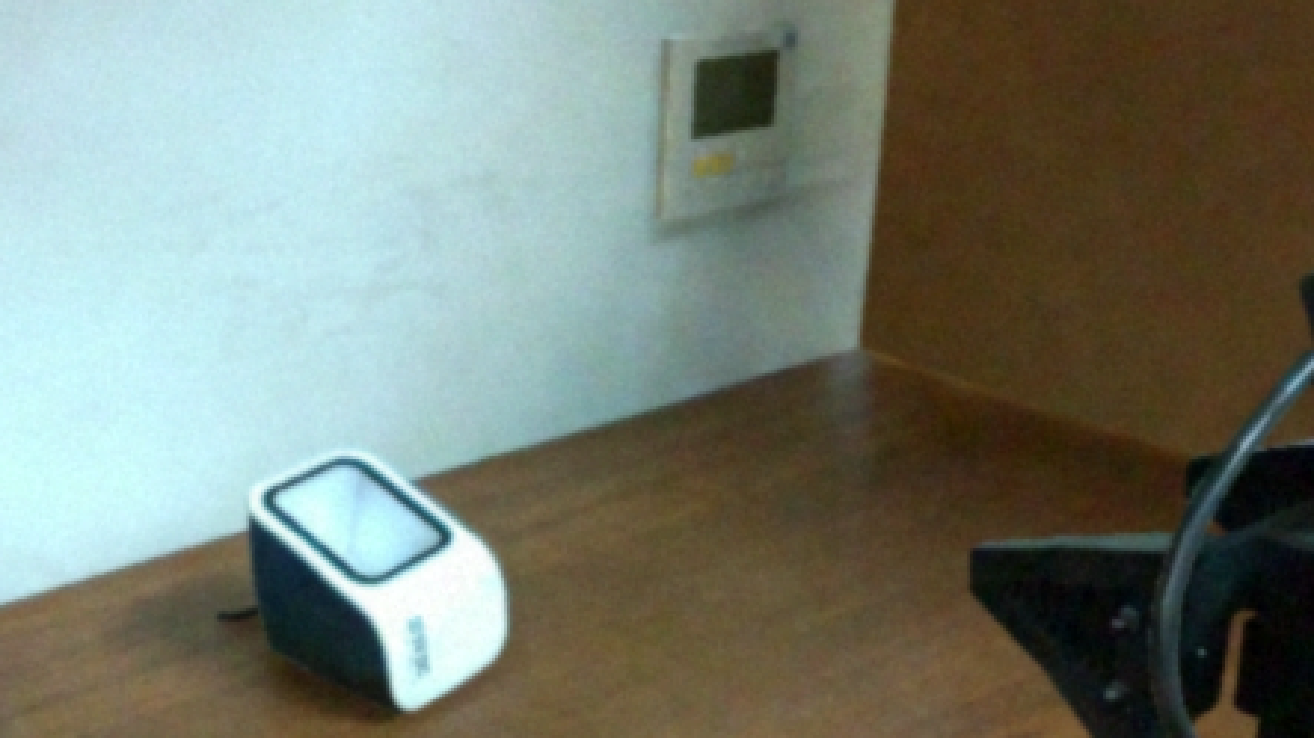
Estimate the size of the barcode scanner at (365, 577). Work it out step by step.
Actual size ≈ 14.5 cm
Edges: (249, 514), (500, 651)
Apparent size = √((500 − 249)² + (651 − 514)²) = 286 px
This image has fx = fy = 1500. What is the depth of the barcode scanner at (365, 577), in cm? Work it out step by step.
Depth = focal length × actual size ÷ apparent size = 1500 × 14.5 ÷ 286 = 76.0 cm
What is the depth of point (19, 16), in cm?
72.9
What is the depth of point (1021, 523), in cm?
91.6
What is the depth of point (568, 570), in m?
0.862
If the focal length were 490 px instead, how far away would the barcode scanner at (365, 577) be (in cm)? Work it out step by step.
Depth = focal length × actual size ÷ apparent size = 490 × 14.5 ÷ 286 = 24.8 cm
